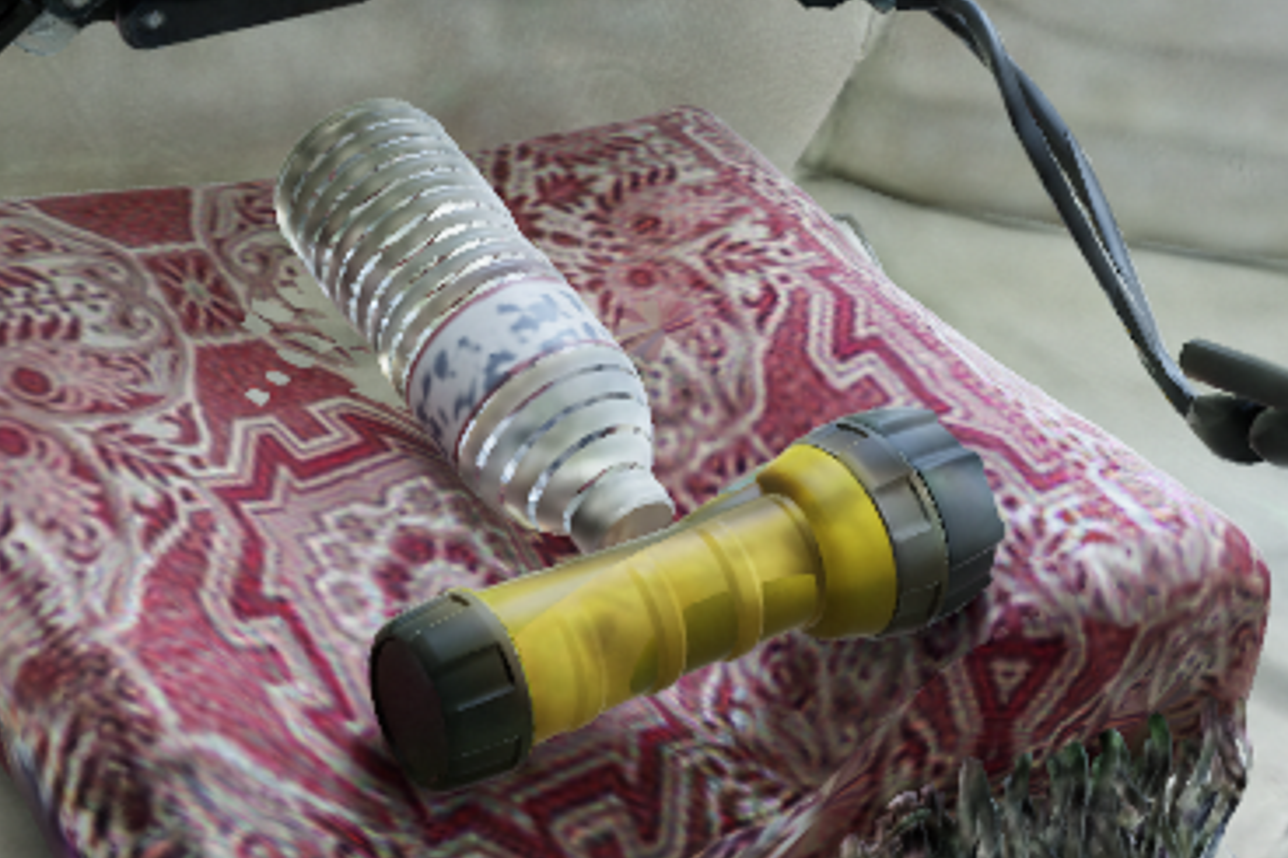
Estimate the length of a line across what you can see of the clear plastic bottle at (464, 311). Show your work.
Actual size ≈ 6.7 cm
Opposite edges: (385, 374), (540, 252)
Size in pixels = √((540 − 385)² + (374 − 252)²) = 197 px
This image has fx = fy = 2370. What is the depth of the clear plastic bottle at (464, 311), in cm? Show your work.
Distance = focal length × actual size ÷ size in pixels = 2370 × 6.7 ÷ 197 = 80.6 cm
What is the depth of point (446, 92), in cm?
99.2
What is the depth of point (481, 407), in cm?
76.9
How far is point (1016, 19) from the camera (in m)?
1.19
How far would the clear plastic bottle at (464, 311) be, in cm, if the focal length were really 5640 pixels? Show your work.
Distance = focal length × actual size ÷ size in pixels = 5640 × 6.7 ÷ 197 = 191.8 cm
